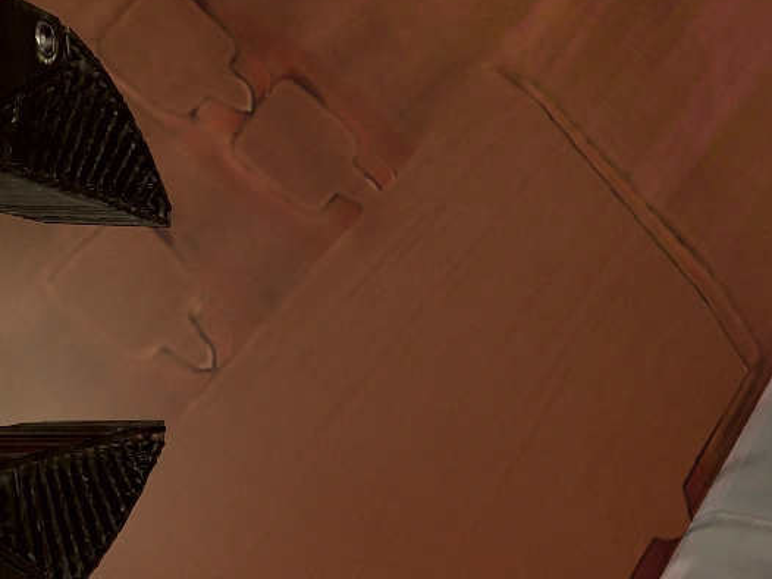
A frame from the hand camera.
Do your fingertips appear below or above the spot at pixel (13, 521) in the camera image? Above.
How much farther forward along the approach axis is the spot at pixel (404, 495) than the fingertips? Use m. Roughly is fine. Approx. 0.19 metres.
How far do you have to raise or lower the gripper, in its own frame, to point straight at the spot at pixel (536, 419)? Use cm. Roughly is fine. 4 centimetres down.
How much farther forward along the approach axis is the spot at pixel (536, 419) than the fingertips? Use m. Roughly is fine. Approx. 0.24 metres.
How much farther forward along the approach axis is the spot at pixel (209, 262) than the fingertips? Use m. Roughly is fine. Approx. 0.13 metres.
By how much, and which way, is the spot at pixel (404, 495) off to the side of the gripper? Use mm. 23 millimetres right.
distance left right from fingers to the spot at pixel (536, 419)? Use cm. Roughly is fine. 7 centimetres right.
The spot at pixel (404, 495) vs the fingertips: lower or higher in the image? Lower.
